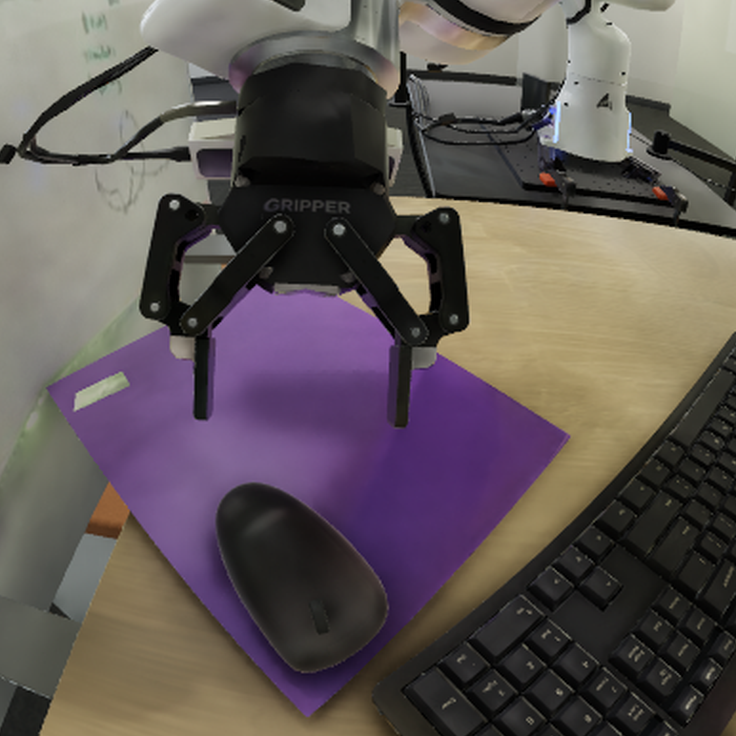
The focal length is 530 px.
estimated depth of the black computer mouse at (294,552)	231 mm
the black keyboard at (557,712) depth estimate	191 mm
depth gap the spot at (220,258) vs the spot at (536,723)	398 mm
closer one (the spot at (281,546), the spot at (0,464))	The spot at (281,546)
